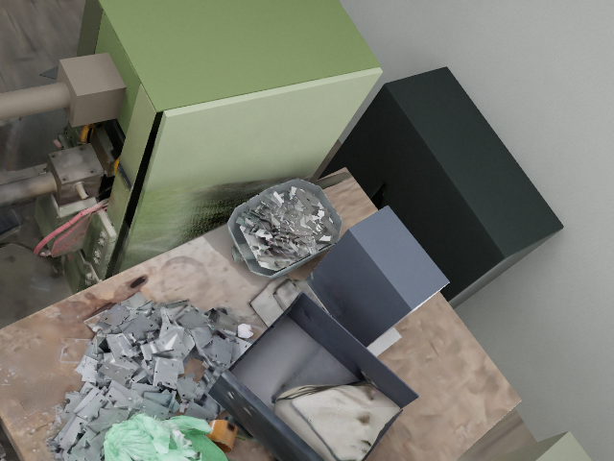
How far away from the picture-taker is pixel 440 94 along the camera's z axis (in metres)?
2.51

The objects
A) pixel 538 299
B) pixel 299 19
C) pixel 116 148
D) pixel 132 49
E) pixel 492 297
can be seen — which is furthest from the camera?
pixel 492 297

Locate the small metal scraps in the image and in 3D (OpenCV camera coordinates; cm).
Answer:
(306, 221), at (-0.1, -2.5, 198.8)

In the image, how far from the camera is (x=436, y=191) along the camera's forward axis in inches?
94.06

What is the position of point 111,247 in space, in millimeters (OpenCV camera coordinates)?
(-525, 45, 1911)

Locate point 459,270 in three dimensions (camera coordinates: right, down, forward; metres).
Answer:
(0.519, 0.136, 2.424)

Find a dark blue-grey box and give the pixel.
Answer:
(300, 339)

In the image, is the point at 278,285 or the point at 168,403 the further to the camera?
the point at 278,285

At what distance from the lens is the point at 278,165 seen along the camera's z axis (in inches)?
76.21

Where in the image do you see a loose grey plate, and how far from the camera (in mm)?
[137, 328], 1684 mm

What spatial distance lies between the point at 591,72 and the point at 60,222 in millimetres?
1617

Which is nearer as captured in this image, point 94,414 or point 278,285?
point 94,414

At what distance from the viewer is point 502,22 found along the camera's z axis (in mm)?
2379

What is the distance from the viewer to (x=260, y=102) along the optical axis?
5.174ft

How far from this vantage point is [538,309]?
8.683 ft

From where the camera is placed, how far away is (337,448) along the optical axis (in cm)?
162.1

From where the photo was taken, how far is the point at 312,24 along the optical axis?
173.2 centimetres

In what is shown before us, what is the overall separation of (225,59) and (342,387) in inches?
32.67

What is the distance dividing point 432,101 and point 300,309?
41.01 inches

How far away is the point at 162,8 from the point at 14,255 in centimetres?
116.7
